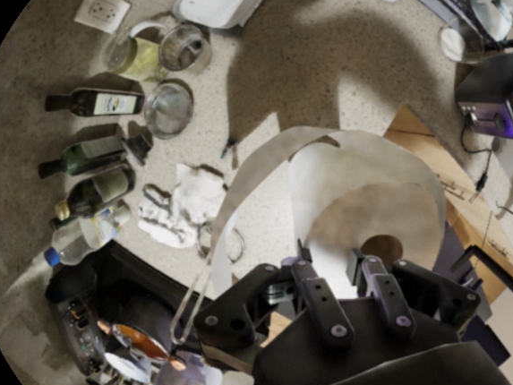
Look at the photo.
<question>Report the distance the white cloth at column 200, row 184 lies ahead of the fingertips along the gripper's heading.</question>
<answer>315 millimetres</answer>
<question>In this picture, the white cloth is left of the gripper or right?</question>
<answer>Left</answer>
